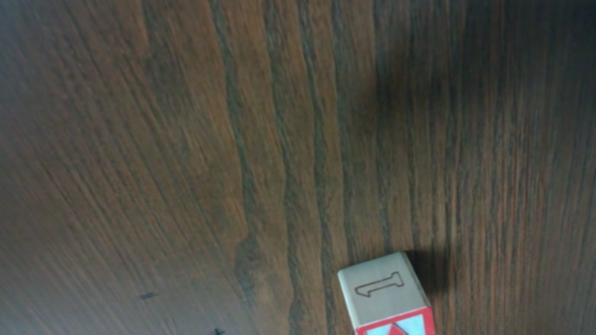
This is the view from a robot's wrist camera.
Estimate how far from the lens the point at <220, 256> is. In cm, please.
19
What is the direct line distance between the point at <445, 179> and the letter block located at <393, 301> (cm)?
5
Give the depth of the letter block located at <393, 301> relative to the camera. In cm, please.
19
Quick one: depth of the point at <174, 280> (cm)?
20
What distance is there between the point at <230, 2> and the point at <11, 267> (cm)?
13
